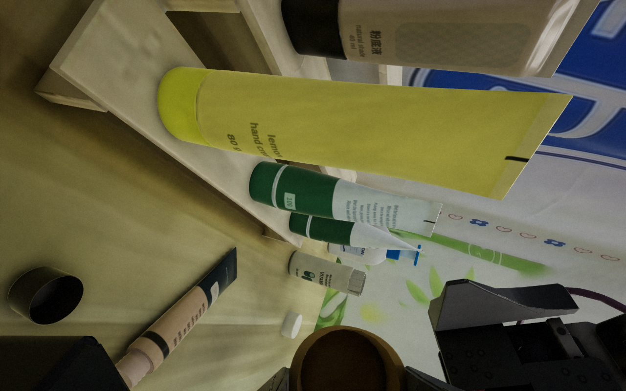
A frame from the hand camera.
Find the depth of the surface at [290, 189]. Approximately 21.5 cm.
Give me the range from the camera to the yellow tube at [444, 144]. Approximately 10.9 cm.
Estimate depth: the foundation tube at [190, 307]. Approximately 23.8 cm.
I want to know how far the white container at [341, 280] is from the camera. Approximately 42.9 cm.
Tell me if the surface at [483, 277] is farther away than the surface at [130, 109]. Yes.
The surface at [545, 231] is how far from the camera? Approximately 57.6 cm.
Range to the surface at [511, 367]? Approximately 21.7 cm.
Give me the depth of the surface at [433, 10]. Approximately 12.1 cm.
